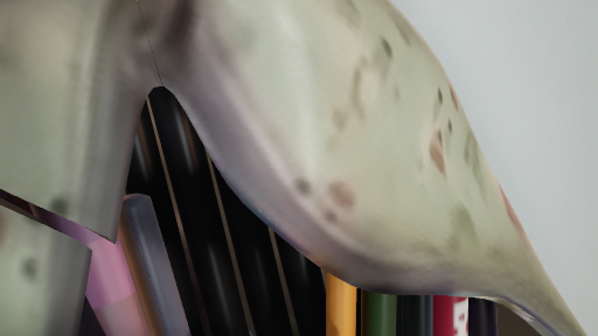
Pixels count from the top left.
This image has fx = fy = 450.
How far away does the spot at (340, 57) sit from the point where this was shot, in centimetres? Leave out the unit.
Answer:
7.0
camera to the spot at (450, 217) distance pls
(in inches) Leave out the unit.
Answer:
3.5
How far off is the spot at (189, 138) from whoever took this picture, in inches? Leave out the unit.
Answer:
4.3
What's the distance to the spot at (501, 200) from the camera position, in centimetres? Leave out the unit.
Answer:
11.1
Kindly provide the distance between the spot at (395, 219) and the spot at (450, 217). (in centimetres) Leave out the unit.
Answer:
1.6
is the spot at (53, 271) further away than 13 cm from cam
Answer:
no
